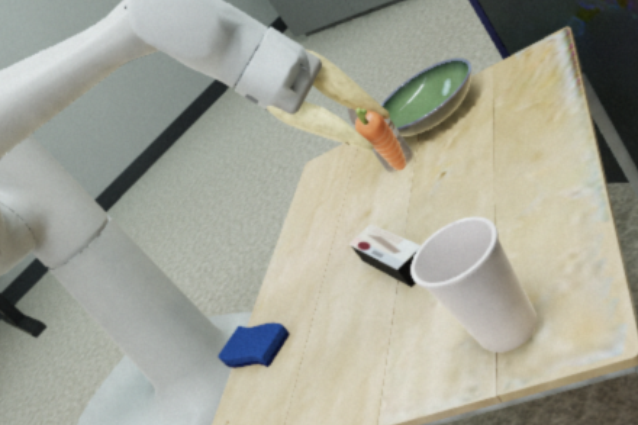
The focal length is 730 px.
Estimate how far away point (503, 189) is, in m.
1.05
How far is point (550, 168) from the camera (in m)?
1.01
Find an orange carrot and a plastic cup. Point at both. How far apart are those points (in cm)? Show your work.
Orange carrot: at (393, 154), depth: about 90.6 cm
Plastic cup: at (451, 273), depth: about 83.3 cm
Gap in the image plane: about 15.5 cm
Depth gap = 90.6 - 83.3 = 7.3 cm
Distance = sqrt(gap in the image plane^2 + depth gap^2) = sqrt(15.5^2 + 7.3^2) = 17.1 cm
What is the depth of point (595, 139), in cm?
100.1
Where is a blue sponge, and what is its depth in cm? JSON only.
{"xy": [264, 338], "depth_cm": 110.4}
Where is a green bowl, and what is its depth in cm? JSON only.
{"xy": [418, 106], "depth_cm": 143.1}
